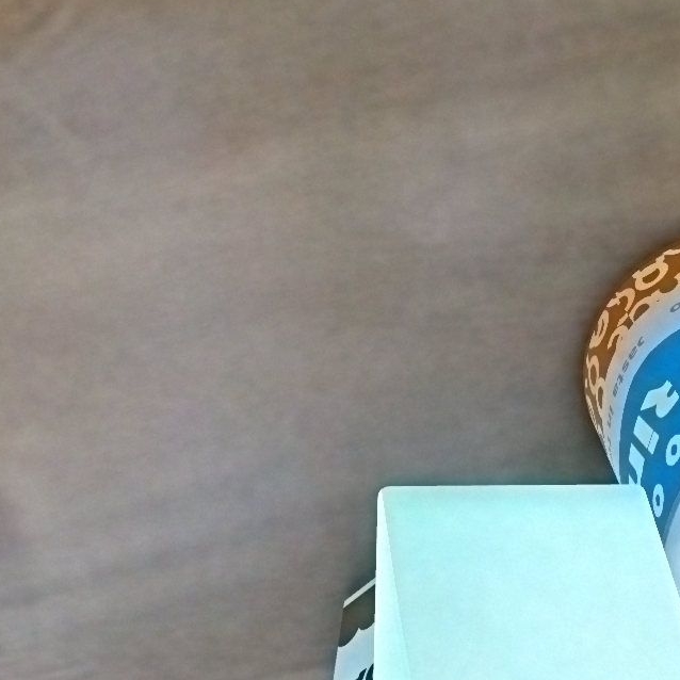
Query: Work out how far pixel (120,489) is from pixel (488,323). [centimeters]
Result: 9.0 cm.
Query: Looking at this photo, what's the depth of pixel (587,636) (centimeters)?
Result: 13.0 cm.
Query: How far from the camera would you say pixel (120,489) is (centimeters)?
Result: 27.5 cm.
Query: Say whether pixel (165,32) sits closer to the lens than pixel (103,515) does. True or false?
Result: True.
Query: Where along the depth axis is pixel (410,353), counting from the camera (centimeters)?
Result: 26.0 cm.
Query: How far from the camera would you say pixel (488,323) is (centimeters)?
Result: 25.7 cm.
